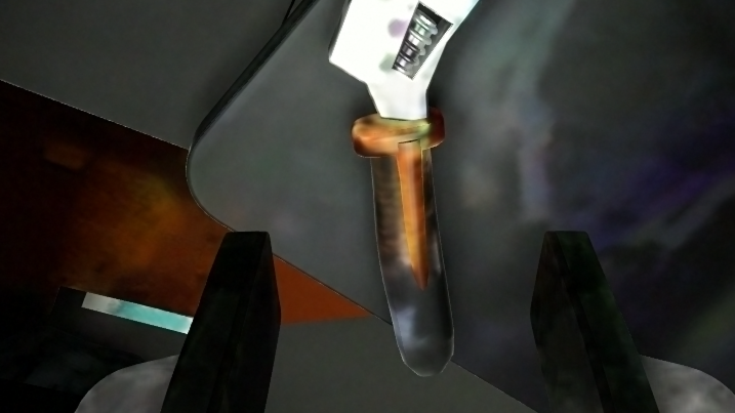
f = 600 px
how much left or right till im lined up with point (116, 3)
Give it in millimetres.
left 80 mm
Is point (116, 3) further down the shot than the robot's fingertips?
no
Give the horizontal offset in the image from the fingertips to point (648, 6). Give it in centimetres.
right 7.2 cm
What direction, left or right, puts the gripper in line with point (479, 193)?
right
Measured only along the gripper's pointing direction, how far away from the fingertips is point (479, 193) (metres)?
approximately 0.085 m
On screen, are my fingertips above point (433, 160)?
no
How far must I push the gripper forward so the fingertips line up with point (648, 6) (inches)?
approximately 3.7 in
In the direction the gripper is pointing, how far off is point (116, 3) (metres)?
approximately 0.089 m
